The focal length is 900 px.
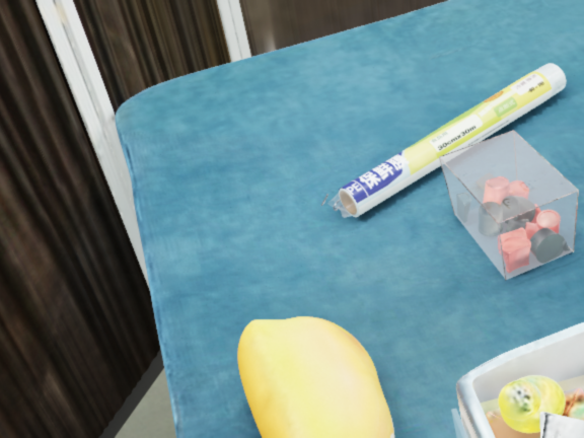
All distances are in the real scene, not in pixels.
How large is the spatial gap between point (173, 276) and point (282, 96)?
314mm

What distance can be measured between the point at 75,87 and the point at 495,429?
0.78m

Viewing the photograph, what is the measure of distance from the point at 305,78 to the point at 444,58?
17.5 cm

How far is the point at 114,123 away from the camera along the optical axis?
1208mm

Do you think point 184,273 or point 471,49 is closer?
point 184,273

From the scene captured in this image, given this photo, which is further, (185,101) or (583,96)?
(185,101)

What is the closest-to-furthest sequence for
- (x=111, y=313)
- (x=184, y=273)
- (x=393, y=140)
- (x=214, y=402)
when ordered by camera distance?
(x=214, y=402) → (x=184, y=273) → (x=393, y=140) → (x=111, y=313)

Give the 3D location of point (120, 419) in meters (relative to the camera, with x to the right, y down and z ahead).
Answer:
(-0.262, 0.306, 1.375)

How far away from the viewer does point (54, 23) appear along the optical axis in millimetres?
1073

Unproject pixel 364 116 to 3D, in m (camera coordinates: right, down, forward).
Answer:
(0.086, -0.122, 1.072)

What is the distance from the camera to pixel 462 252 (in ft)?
2.90

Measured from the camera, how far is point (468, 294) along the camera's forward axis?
2.768ft

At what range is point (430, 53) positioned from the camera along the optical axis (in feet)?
3.76

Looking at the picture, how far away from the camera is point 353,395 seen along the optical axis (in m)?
0.69

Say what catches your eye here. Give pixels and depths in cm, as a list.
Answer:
- yellow ball (532, 391): 48.8 cm
- clear box (501, 176): 84.1 cm

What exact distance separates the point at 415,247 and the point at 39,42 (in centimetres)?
51.0

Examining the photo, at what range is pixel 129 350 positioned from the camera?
4.442 ft

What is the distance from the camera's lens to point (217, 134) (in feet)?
3.58
